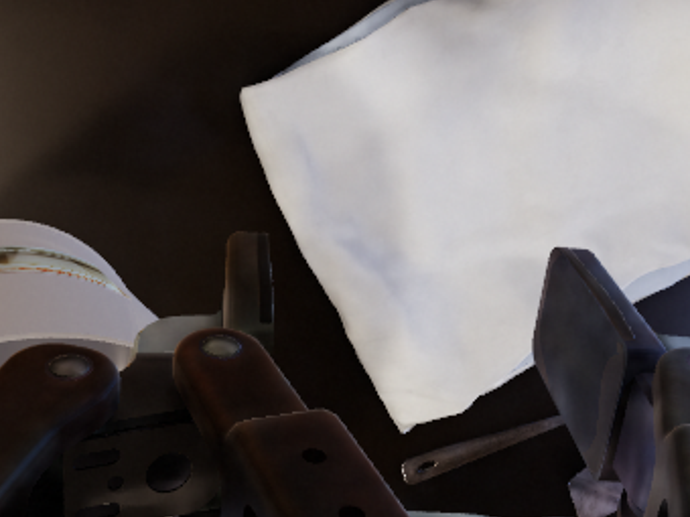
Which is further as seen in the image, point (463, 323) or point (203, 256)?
point (463, 323)

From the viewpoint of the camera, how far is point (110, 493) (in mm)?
118

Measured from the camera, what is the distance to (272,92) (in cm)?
57.1

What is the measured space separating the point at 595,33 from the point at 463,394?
237 mm

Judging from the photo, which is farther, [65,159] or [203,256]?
[203,256]

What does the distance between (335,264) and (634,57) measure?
0.229 meters

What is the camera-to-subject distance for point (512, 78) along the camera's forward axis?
0.634 meters

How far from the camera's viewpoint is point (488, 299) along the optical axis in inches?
25.80

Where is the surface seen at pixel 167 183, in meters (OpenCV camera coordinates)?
(-0.106, -0.045, 0.589)

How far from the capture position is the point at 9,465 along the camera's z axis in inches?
3.85

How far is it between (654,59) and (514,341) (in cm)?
19.8

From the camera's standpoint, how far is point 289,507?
0.090 metres

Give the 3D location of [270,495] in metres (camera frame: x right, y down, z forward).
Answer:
(-0.007, 0.022, 0.092)

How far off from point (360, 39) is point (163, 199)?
150mm

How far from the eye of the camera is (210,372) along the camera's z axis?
4.64 inches

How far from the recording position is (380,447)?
68.6cm

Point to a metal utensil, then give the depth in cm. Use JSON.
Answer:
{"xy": [412, 473], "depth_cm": 69.7}

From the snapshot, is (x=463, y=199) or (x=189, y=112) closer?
(x=189, y=112)
